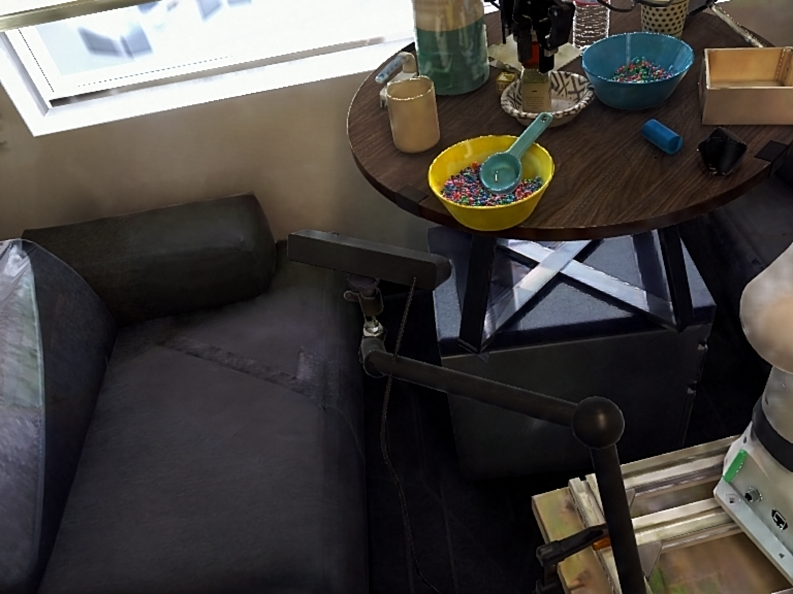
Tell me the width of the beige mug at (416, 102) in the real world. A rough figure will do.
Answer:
8 centimetres or so.
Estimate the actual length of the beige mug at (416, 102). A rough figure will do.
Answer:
It comes to about 12 centimetres.
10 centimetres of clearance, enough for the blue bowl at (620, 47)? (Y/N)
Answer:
N
